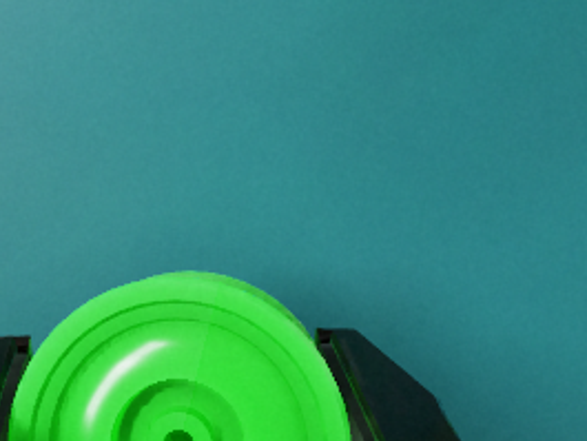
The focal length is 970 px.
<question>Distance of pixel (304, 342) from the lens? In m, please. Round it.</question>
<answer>0.10m</answer>
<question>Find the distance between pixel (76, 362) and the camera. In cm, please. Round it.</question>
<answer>10cm</answer>
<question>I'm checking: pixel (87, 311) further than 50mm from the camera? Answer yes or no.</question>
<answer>yes</answer>
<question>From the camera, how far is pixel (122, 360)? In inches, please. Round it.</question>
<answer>4in</answer>
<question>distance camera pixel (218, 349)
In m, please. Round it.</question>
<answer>0.10m</answer>
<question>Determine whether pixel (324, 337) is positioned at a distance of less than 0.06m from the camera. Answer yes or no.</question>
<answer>no</answer>
